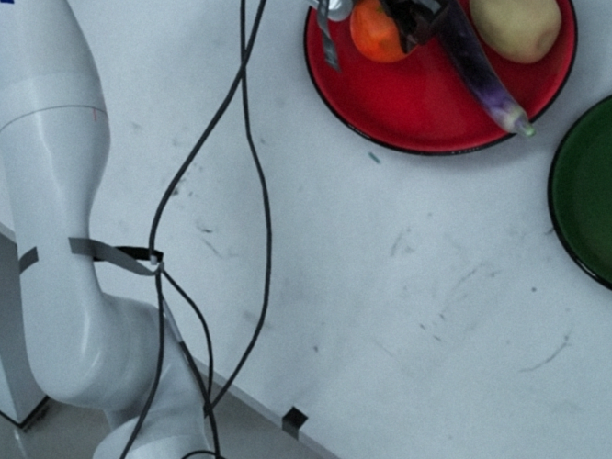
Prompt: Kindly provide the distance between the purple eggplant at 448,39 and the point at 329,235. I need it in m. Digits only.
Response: 0.21

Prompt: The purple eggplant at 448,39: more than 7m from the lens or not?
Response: No.

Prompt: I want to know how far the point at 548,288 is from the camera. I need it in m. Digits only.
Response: 3.77

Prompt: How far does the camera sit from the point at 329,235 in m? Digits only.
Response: 3.81

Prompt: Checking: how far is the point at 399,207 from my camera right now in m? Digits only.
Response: 3.82

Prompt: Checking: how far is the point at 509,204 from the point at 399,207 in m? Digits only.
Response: 0.10

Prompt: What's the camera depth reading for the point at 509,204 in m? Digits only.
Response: 3.81

